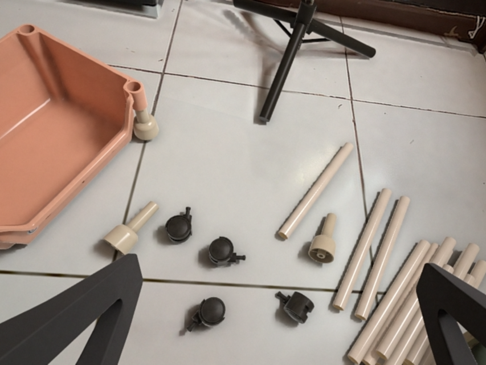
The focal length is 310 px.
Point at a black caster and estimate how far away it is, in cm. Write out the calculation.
Location: (208, 314)
Endpoints: (197, 311), (219, 324)
Span in the image = √((219 − 197)² + (324 − 311)²) = 26 px
Actual span ≈ 3.6 cm
Distance = focal length × actual span ÷ span in the image = 310 × 3.6 ÷ 26 = 42.9 cm
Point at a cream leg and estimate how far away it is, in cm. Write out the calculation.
Location: (119, 238)
Endpoints: (113, 247), (156, 204)
Span in the image = √((156 − 113)² + (247 − 204)²) = 61 px
Actual span ≈ 8.6 cm
Distance = focal length × actual span ÷ span in the image = 310 × 8.6 ÷ 61 = 43.7 cm
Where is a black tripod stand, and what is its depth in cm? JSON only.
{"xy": [301, 22], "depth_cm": 62.9}
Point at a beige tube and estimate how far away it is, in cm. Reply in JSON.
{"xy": [387, 245], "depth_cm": 53.2}
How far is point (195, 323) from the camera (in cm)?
42.7
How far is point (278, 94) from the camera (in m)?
0.618
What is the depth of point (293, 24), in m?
0.650
